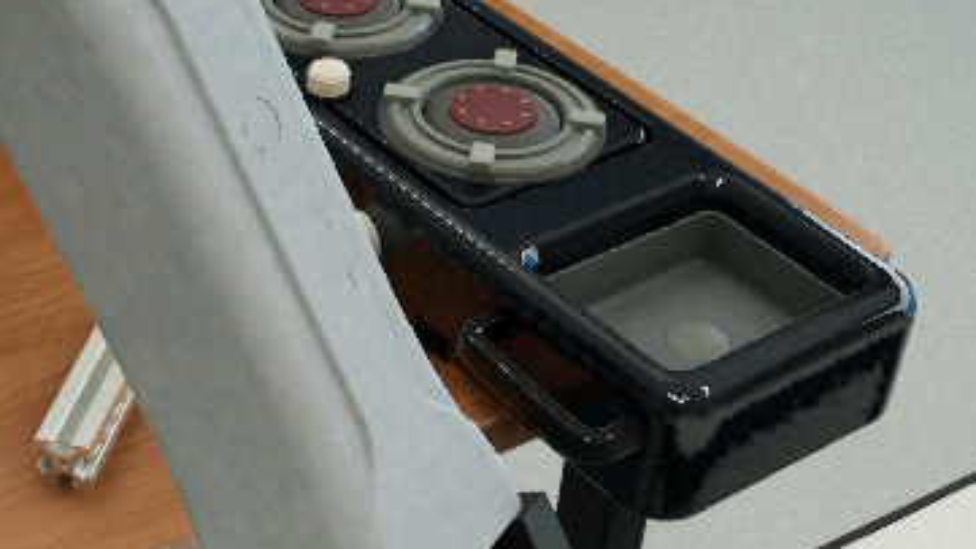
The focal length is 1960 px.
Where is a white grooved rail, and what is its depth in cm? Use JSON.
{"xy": [77, 417], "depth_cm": 71.7}
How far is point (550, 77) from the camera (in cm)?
82.6
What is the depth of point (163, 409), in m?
0.440
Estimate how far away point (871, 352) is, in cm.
72.1
